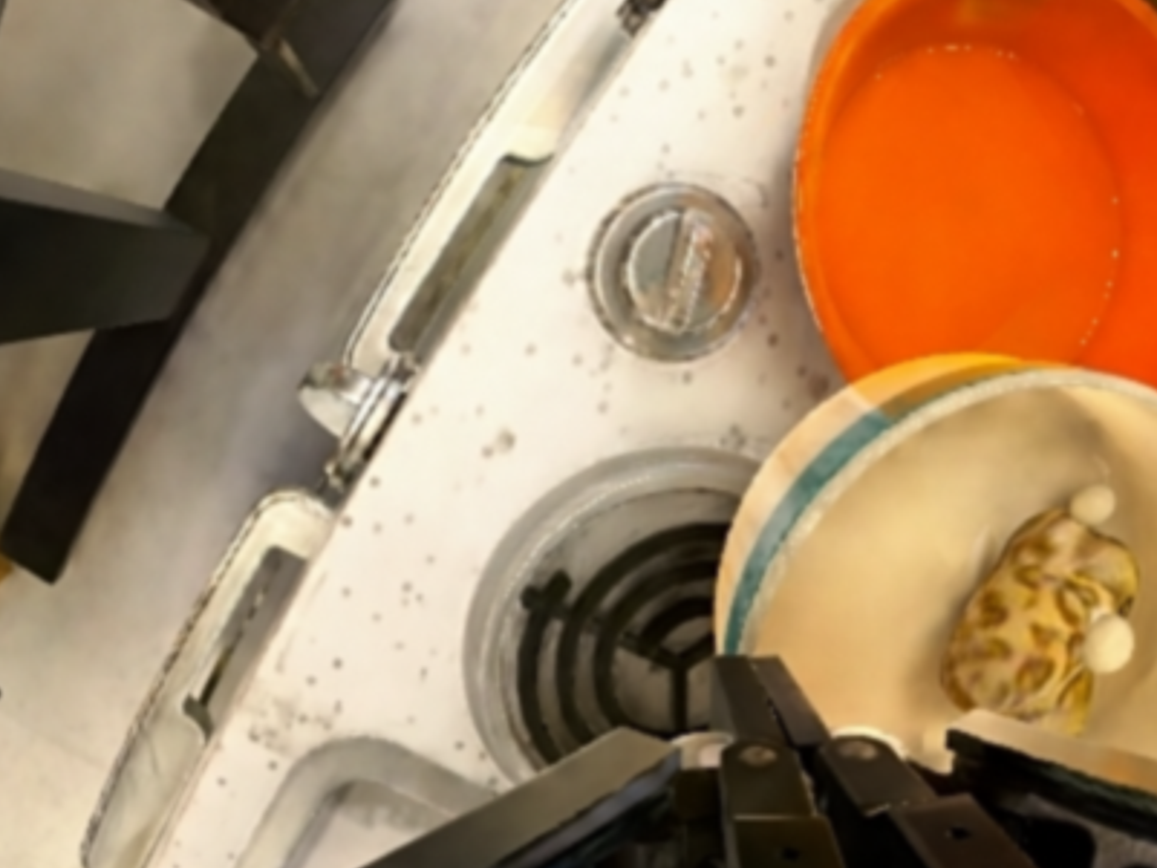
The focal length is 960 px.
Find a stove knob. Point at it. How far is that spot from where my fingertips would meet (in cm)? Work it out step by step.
Where the fingertips would meet: pixel (742, 699), depth ≈ 17.2 cm
Stove knob: pixel (673, 260), depth ≈ 26.4 cm
Ahead = object depth - fingertip depth = 26.4 - 17.2 = 9.2 cm
Right of the fingertips ≈ -0.4 cm
Down from the fingertips ≈ -10.6 cm
Straight-line distance = √(ahead² + right² + down²) = √(9.2² + (-0.4)² + (-10.6)²) = 14.0 cm
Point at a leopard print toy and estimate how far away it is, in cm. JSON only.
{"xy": [1089, 575], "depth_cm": 19.6}
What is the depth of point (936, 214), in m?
0.268
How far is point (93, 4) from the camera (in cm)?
69.1
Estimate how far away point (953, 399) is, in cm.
15.5
